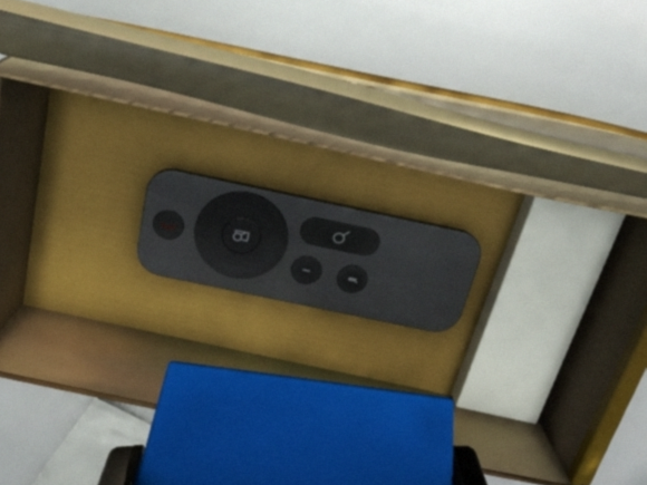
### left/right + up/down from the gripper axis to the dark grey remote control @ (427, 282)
You'd move 5.7 cm right and 2.3 cm down.

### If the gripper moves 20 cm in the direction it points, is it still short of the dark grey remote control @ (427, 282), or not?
no

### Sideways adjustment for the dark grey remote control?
5.7 cm right, more or less.

